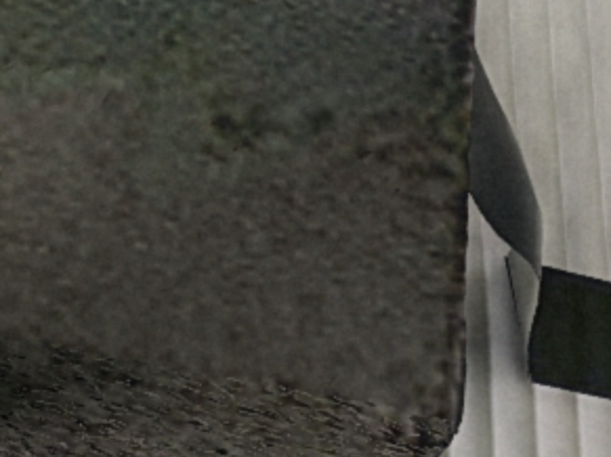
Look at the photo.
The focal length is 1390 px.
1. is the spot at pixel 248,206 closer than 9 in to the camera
yes
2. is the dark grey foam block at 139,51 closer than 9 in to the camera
yes
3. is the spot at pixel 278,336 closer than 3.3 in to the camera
no
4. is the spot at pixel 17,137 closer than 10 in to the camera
yes
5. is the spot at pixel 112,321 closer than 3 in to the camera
no
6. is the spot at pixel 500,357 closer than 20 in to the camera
yes
